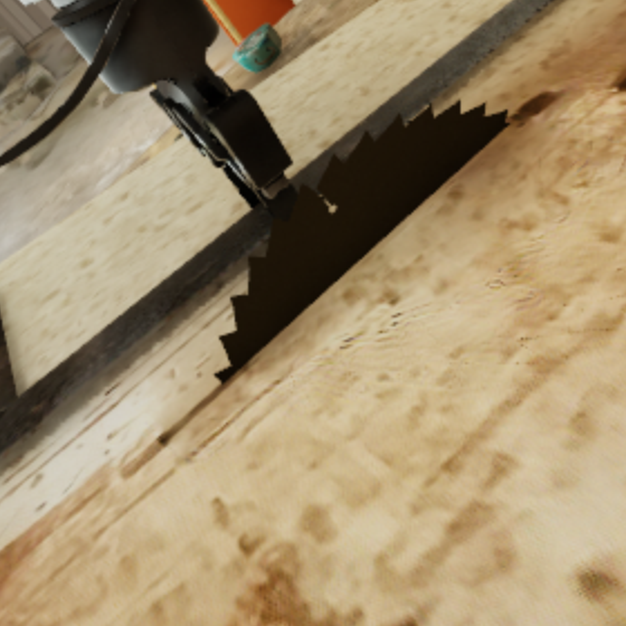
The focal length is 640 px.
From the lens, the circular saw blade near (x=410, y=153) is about 36.2 cm away.
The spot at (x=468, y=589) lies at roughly 22.9 cm from the camera.
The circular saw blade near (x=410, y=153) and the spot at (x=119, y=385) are 22.6 cm apart.
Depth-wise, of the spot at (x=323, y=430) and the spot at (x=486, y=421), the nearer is the spot at (x=486, y=421).
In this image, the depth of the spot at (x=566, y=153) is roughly 34.4 cm.
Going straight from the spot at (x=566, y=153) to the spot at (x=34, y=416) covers 35.6 cm.
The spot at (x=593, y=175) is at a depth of 32.0 cm.
